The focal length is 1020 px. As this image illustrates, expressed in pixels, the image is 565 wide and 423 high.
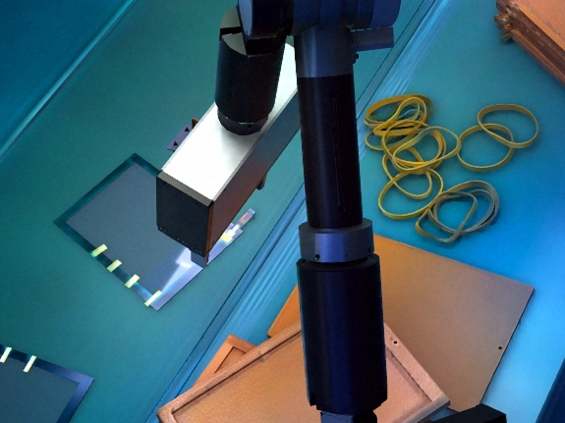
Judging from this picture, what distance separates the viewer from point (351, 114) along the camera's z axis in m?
0.615

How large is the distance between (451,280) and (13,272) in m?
0.547

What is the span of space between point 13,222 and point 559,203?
690mm

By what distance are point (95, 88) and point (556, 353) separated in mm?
751

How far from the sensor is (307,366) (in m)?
0.651

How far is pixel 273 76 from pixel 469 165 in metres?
0.613

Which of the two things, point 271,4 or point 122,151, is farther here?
point 122,151

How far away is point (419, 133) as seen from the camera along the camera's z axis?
124.7 centimetres

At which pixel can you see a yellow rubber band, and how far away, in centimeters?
(513, 145), 121.9 centimeters

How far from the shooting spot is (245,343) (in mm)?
1097

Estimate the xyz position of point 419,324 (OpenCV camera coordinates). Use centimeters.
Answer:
(14.9, 12.3, 110.7)

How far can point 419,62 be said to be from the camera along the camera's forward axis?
135.2 centimetres

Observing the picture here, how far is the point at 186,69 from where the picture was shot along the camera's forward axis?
1.440 meters

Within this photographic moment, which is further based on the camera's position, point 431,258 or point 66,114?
point 66,114

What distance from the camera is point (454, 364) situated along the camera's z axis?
1.070m

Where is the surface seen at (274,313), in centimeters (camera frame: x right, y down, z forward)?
(-0.9, 11.7, 115.9)

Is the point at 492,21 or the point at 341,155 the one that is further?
the point at 492,21

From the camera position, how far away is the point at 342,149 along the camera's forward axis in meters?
0.614
